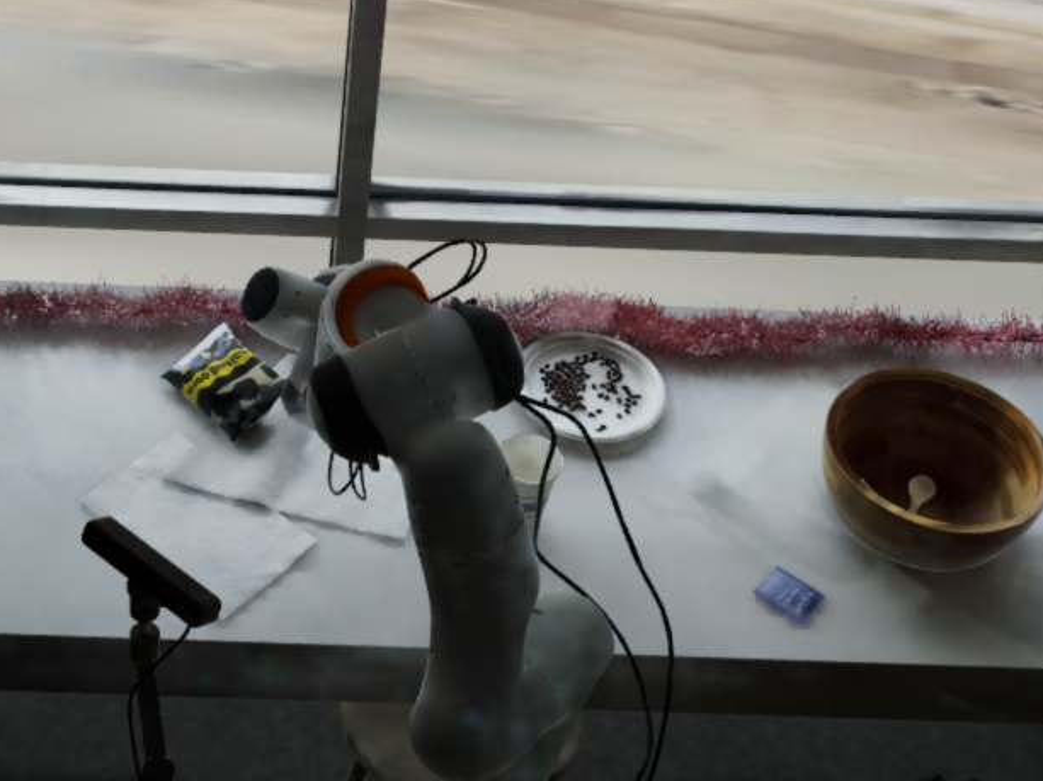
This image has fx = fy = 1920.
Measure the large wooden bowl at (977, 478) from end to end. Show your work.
Actual span ≈ 28.5 cm
Endpoints: (827, 418), (1034, 522)
Span in pixels = √((1034 - 827)² + (522 - 418)²) = 232 px
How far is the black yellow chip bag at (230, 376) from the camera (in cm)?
270.3
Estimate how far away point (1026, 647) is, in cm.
247.1
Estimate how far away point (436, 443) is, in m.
1.804
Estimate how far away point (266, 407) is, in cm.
266.7
